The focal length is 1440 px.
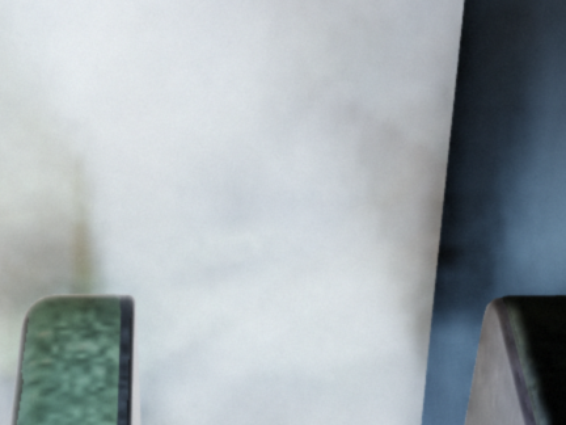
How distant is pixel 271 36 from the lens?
8.5 cm

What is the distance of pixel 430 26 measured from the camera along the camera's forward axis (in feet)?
0.281

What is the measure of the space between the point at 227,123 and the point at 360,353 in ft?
0.071

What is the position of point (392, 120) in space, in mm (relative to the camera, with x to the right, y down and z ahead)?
(7, -6, 89)

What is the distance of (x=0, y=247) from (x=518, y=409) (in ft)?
0.114

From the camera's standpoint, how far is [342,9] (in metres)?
0.084

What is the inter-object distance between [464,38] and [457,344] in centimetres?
2.5

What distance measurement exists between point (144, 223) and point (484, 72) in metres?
0.023

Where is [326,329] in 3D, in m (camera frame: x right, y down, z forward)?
(0.003, 0.008, 0.100)

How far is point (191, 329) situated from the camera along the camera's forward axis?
0.099 meters

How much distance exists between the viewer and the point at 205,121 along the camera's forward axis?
89 mm

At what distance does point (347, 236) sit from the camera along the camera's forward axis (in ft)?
0.312

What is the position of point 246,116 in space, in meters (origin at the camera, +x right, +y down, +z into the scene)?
(-0.002, -0.006, 0.089)

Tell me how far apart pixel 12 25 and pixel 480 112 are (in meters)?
0.030

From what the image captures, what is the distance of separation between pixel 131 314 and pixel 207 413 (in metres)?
0.020

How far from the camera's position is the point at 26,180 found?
9.1 cm

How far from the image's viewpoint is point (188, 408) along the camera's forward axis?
0.104 meters

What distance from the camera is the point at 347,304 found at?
0.324 ft
